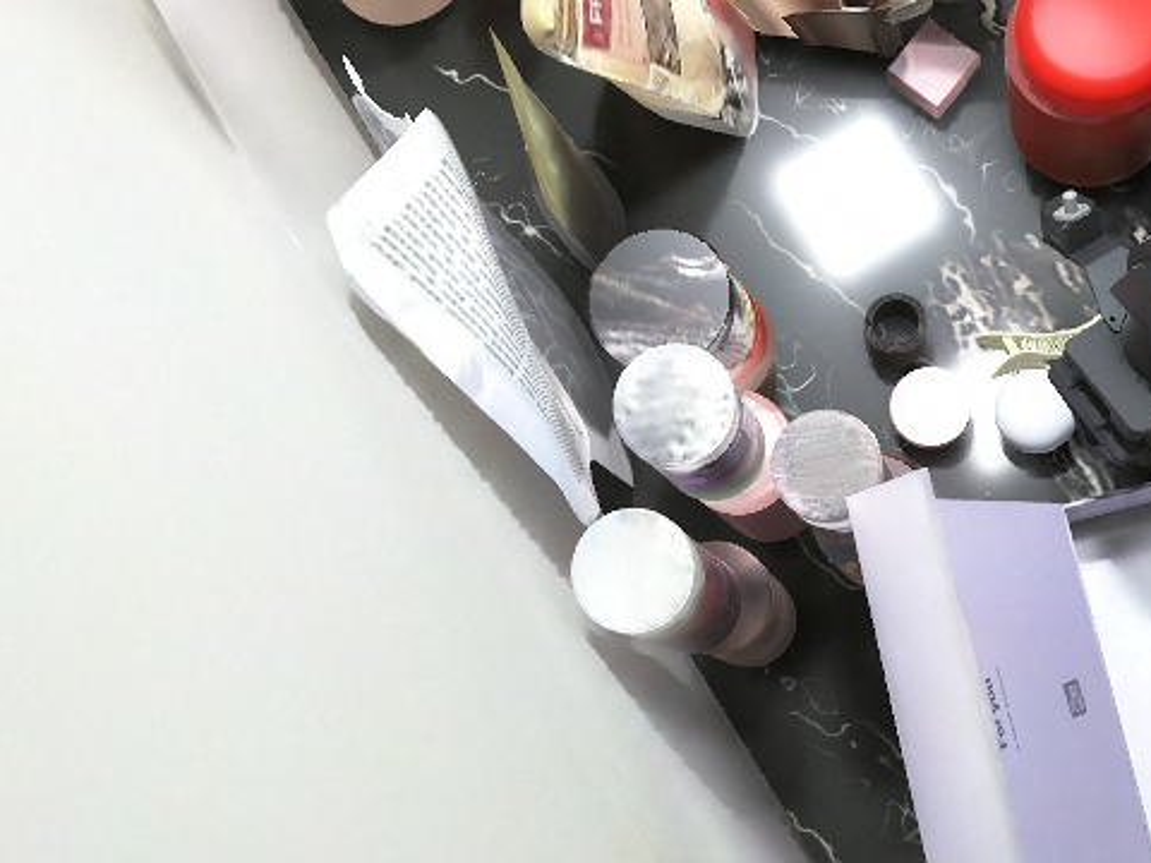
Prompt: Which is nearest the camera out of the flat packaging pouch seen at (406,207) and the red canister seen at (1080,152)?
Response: flat packaging pouch

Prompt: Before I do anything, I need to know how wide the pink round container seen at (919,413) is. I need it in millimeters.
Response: 50

